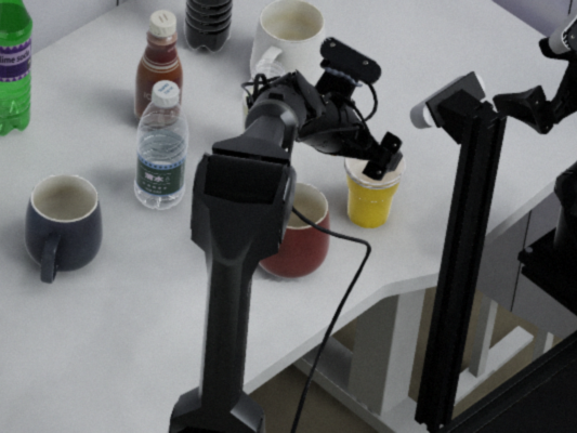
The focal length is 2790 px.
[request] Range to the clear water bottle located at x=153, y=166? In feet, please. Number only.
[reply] 10.8
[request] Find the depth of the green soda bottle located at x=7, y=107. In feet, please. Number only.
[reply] 11.0
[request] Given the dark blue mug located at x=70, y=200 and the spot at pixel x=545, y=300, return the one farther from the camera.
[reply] spot at pixel x=545, y=300
